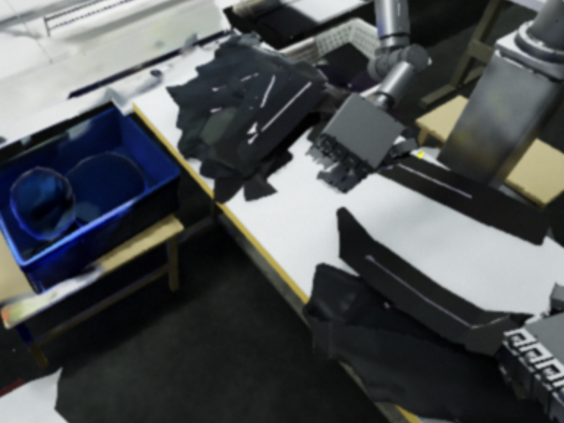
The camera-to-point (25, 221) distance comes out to 1.28 meters.
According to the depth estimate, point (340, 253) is 1.19 meters from the camera.
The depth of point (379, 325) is 1.14 meters.
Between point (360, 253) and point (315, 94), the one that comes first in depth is point (360, 253).
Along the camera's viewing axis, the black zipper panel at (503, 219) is 1.37 meters out.
